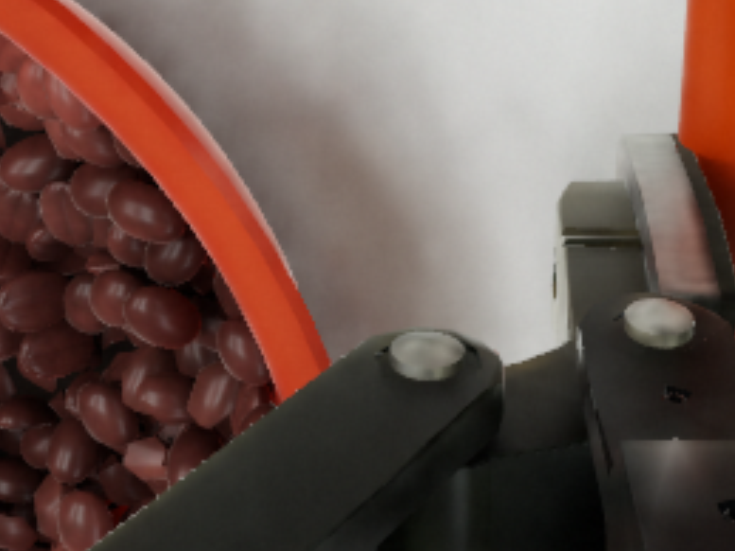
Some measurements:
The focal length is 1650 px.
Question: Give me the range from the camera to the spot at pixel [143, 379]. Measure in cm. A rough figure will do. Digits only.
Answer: 24

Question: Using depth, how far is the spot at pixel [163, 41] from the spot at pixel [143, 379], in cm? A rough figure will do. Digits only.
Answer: 5

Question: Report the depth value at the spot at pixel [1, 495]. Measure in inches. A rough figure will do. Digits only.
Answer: 10

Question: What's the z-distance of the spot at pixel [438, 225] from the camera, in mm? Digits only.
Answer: 232

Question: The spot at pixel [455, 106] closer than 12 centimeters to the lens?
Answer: No.

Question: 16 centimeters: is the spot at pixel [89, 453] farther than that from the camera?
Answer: Yes.

